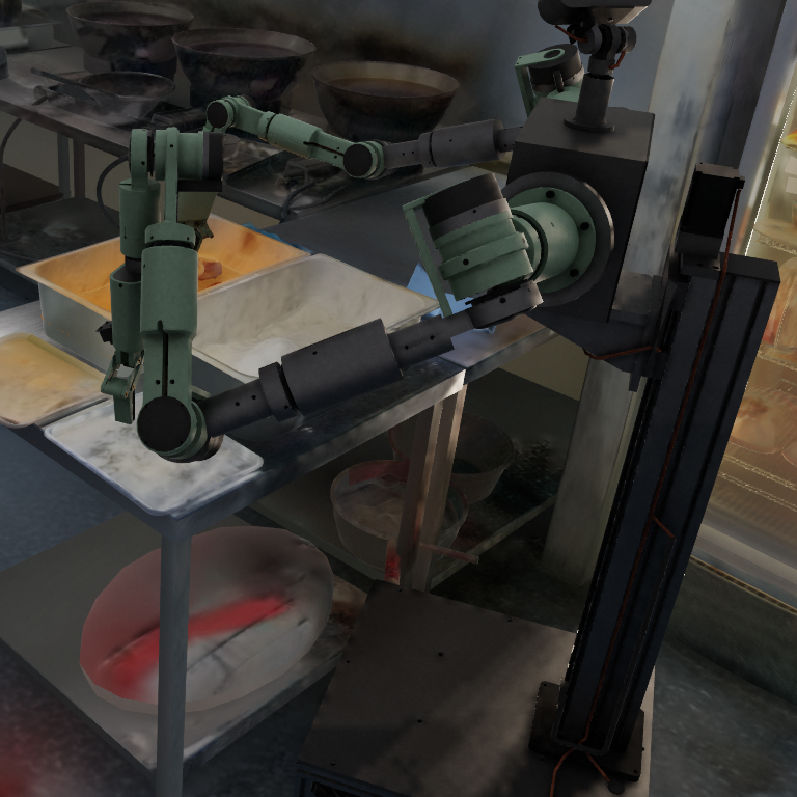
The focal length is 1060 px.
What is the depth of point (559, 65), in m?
1.760
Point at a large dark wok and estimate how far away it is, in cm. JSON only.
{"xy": [218, 71], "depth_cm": 331.9}
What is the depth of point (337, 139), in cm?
202.6
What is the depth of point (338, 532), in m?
2.635
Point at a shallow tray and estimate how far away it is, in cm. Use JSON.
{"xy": [15, 384], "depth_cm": 198.5}
